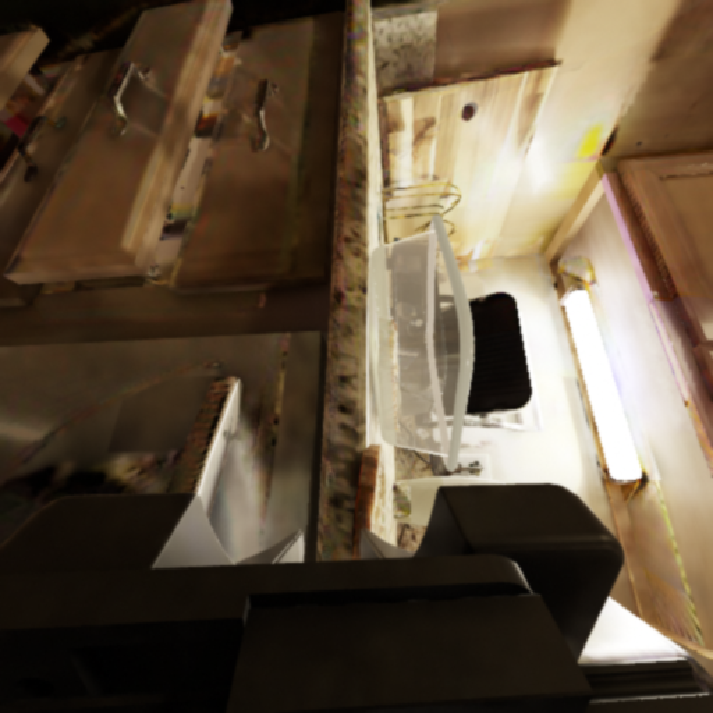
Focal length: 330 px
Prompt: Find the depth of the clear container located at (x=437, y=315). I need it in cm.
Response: 19

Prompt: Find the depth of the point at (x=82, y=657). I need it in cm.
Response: 3

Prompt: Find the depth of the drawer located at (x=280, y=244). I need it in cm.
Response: 32

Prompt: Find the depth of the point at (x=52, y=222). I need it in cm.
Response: 32

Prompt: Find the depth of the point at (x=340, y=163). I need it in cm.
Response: 31

